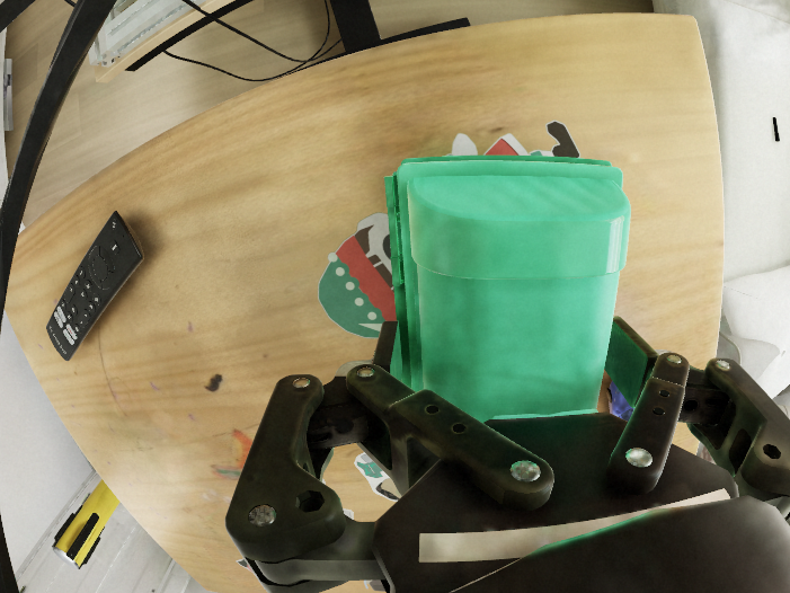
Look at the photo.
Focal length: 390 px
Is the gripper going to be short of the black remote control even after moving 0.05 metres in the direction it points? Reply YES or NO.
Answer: NO
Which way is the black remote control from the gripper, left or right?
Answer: left
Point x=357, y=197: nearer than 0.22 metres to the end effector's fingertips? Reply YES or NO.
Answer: YES
